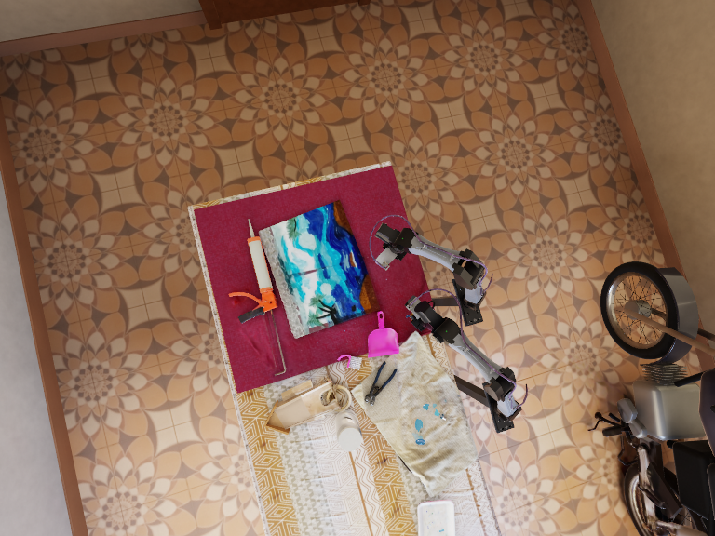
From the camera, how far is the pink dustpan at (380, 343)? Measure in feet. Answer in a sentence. The camera is 4.9 feet from the pink dustpan at (380, 343).
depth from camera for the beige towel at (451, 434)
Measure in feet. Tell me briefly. Close to 4.9 feet.
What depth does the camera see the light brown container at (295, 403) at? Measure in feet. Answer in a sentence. It's roughly 4.5 feet from the lens.
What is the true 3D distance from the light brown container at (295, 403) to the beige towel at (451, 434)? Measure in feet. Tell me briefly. Around 2.2 feet.
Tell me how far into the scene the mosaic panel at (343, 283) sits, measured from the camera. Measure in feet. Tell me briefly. Roughly 4.9 feet.
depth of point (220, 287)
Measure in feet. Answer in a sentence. I'd estimate 4.8 feet.
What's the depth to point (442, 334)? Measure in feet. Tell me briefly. Approximately 4.0 feet.
